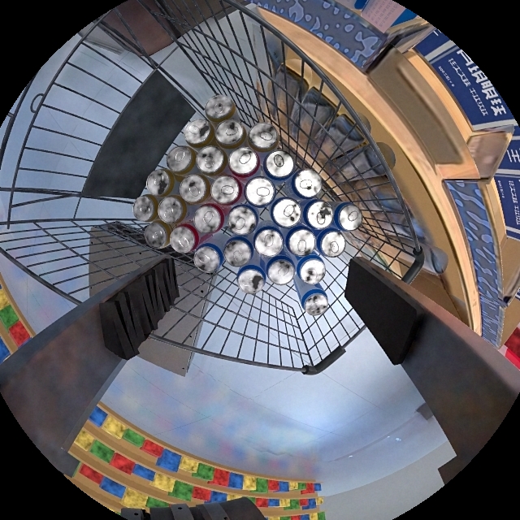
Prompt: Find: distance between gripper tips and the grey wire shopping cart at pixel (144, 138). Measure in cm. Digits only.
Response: 39.3

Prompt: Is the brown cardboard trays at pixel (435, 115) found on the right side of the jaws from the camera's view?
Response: yes

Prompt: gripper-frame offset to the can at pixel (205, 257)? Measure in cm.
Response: left: 11.9, down: 8.0, forward: 30.4

